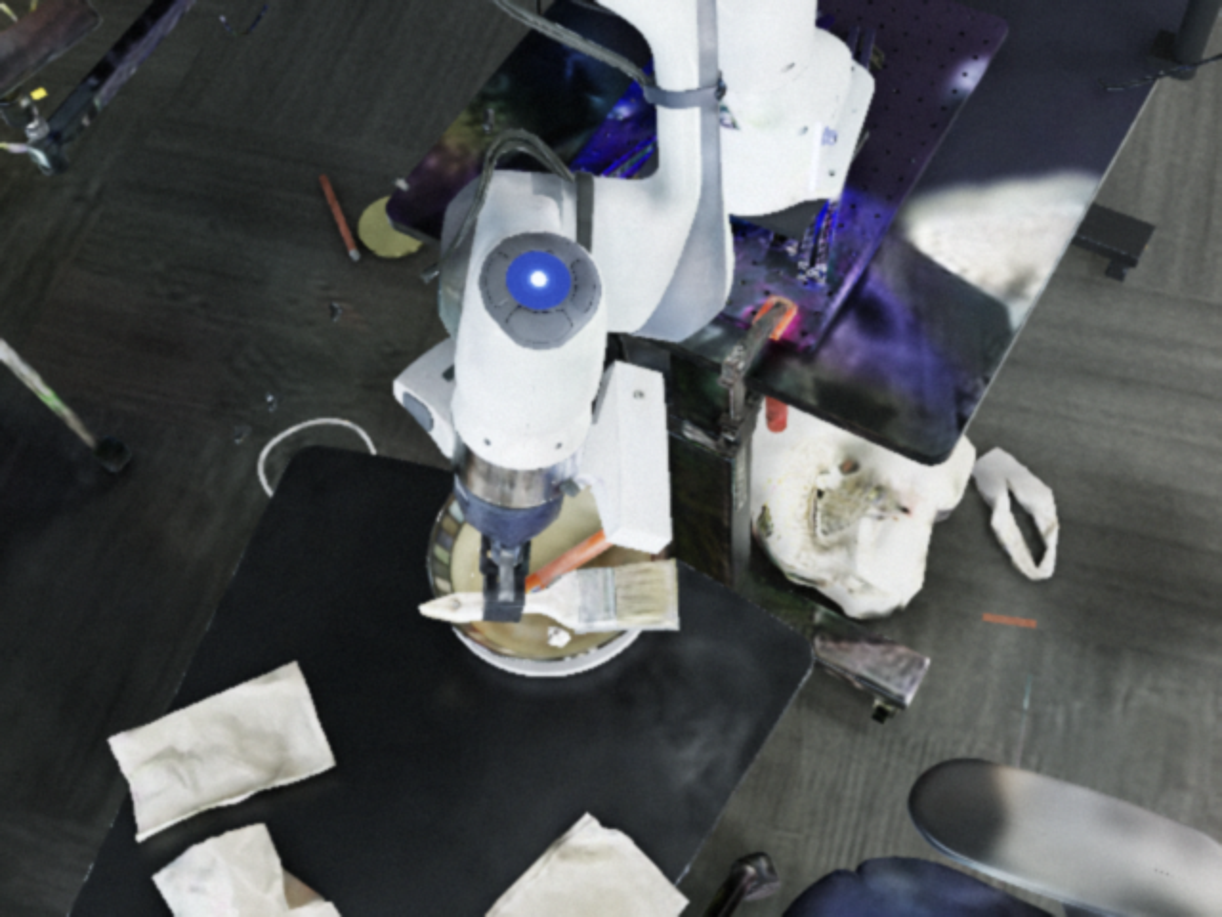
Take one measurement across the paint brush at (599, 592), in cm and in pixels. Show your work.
Real span: about 5.4 cm
Endpoints: (599, 567), (601, 631)
Span in pixels = sqrt((601 - 599)^2 + (631 - 567)^2) = 64 px
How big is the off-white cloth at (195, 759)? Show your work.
Real span: about 15.7 cm
Endpoints: (130, 784), (316, 713)
Span in pixels = sqrt((316 - 130)^2 + (784 - 713)^2) = 199 px
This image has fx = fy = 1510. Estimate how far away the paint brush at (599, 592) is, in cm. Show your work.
Distance = focal length * real span / span in pixels = 1510 * 5.4 / 64 = 127.4 cm
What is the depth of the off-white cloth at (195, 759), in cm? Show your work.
Distance = focal length * real span / span in pixels = 1510 * 15.7 / 199 = 119.1 cm
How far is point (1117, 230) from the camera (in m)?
2.25
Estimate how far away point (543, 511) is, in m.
0.99
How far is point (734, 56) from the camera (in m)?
1.24
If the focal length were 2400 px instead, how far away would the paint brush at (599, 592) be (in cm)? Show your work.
Distance = focal length * real span / span in pixels = 2400 * 5.4 / 64 = 202.5 cm
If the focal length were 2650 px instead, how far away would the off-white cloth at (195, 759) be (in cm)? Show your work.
Distance = focal length * real span / span in pixels = 2650 * 15.7 / 199 = 209.1 cm
